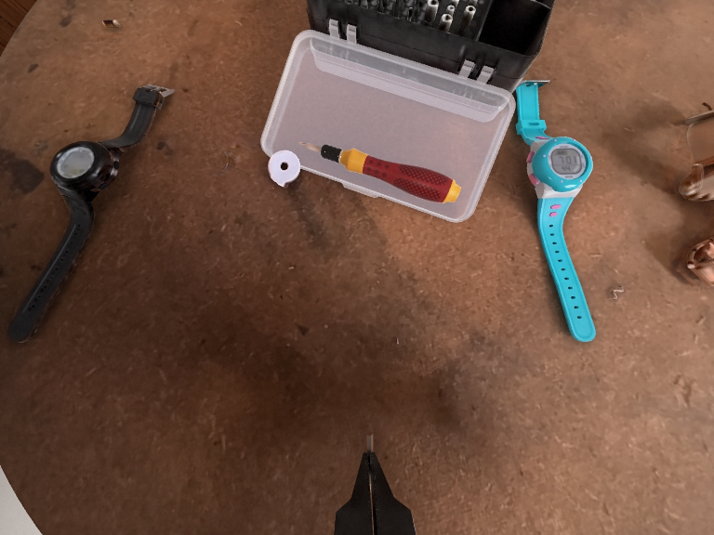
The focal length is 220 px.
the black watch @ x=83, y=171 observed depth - 151 mm
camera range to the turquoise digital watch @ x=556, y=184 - 148 mm
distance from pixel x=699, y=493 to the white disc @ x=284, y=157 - 349 mm
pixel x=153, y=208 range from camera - 168 mm
